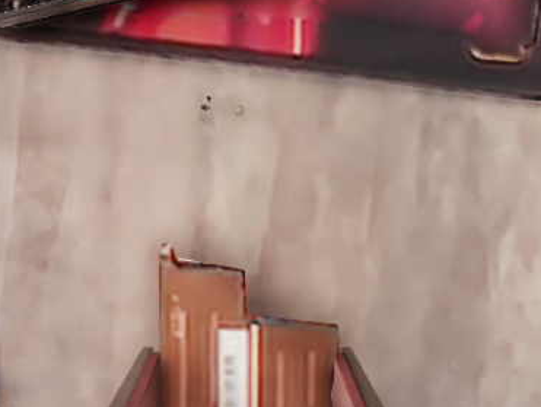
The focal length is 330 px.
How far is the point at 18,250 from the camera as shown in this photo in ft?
0.431

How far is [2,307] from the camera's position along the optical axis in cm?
13.6

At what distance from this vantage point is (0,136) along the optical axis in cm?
12.0

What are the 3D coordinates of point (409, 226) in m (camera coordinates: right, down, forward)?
(0.054, 0.005, 0.140)

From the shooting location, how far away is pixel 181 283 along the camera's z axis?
110 mm

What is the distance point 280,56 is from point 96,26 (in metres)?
0.072

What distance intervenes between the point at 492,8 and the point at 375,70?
0.165 feet

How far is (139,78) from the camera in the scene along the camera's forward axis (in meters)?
0.118

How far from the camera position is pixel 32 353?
14.2 cm

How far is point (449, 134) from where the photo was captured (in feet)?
0.434

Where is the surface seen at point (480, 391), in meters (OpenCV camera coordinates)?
(0.084, 0.071, 0.159)

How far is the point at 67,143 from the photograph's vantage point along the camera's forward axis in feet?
0.402

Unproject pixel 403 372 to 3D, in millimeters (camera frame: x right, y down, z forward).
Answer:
(52, 63, 155)

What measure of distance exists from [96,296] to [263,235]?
0.072 metres

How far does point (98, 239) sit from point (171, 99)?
6.4 centimetres

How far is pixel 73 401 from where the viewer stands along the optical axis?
148mm

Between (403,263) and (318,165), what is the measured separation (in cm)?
5.2
